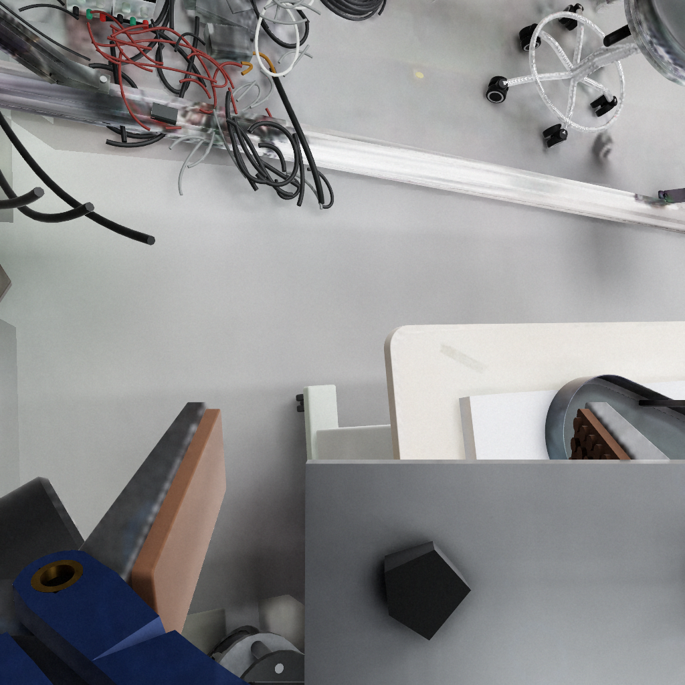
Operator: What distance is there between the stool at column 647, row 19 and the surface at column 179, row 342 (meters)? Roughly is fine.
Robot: 1.1
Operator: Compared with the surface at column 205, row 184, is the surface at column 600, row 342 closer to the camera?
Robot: yes
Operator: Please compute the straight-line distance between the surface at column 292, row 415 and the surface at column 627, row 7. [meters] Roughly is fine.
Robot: 1.1
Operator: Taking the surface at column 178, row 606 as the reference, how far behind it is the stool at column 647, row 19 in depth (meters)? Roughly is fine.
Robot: 1.2
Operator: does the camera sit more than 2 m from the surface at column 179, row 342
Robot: no
